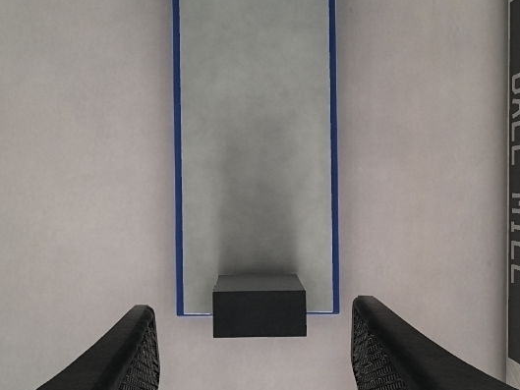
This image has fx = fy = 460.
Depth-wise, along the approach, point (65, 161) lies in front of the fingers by 61 mm.
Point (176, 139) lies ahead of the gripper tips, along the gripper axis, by 38 mm.
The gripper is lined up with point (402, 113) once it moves 57 mm to the right and 49 mm up.
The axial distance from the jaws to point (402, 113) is 65 mm.
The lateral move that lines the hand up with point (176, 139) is 24 mm to the left.
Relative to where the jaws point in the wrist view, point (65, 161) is 32 mm up.
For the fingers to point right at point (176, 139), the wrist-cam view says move up.
